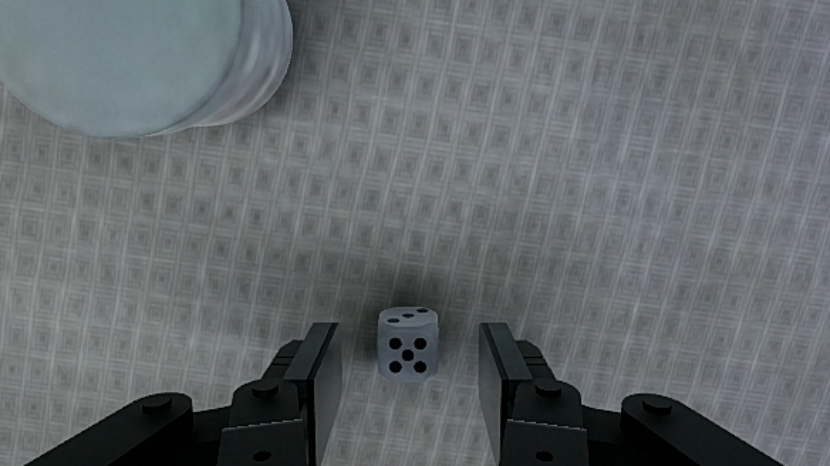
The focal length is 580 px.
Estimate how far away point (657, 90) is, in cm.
16.0
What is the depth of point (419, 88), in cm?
16.0
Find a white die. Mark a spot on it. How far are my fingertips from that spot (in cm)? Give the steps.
Where the fingertips would meet: pixel (409, 366), depth ≈ 15.0 cm
White die: pixel (414, 328), depth ≈ 15.4 cm
Ahead = object depth - fingertip depth = 15.4 - 15.0 = 0.4 cm
Right of the fingertips ≈ 0.1 cm
Down from the fingertips ≈ -0.9 cm
Total distance = √(ahead² + right² + down²) = √(0.4² + 0.1² + (-0.9)²) = 1.0 cm
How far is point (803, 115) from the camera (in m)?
0.16
